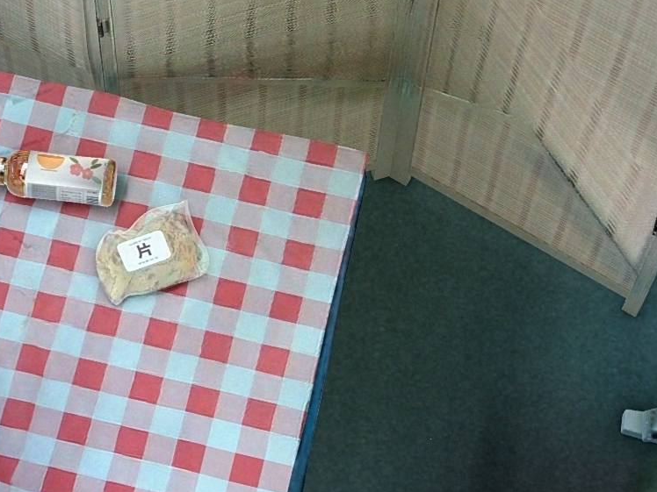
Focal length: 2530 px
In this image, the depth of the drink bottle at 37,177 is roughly 3.47 m.
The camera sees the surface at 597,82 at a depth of 3.69 m.
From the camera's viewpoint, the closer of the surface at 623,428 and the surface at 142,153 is the surface at 142,153.
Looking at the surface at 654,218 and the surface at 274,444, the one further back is the surface at 654,218.
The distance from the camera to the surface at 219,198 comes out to 3.54 m.
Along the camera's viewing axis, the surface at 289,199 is 3.55 m out.
